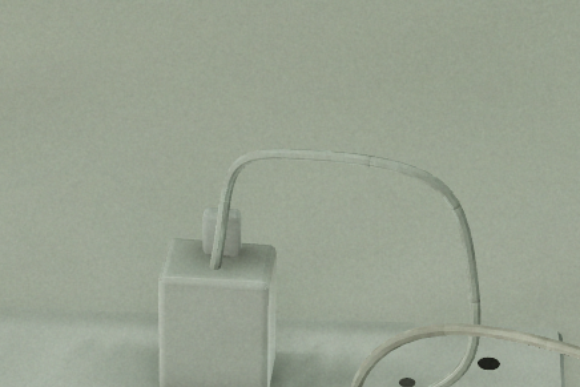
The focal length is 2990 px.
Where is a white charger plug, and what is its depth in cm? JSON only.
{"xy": [208, 350], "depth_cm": 110.1}
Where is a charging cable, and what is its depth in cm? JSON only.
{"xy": [224, 226], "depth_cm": 108.3}
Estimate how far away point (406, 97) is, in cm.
130.8
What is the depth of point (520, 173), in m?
1.258
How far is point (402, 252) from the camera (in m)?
1.203
